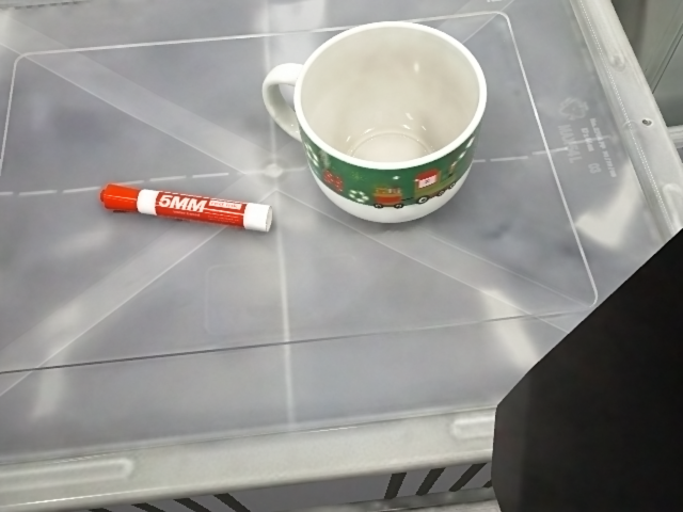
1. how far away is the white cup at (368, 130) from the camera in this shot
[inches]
20.4 inches
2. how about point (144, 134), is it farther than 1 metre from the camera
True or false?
false
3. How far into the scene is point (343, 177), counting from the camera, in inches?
16.8 inches
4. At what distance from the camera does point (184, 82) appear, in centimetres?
55.9 centimetres
